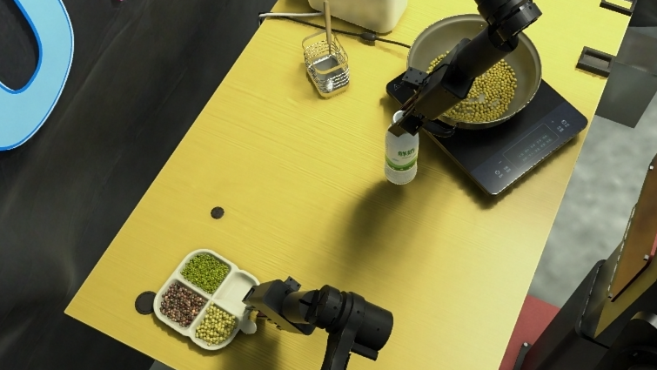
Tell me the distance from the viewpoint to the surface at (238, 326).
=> Approximately 1.25 m
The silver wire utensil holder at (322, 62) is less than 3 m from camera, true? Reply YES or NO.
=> YES
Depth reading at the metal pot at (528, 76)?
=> Approximately 1.37 m
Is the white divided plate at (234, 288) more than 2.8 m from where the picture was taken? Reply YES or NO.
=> NO
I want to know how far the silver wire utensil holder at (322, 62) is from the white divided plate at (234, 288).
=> Approximately 0.54 m
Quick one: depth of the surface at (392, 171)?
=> Approximately 1.28 m
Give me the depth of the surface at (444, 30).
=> Approximately 1.41 m
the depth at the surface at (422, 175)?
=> Approximately 1.38 m
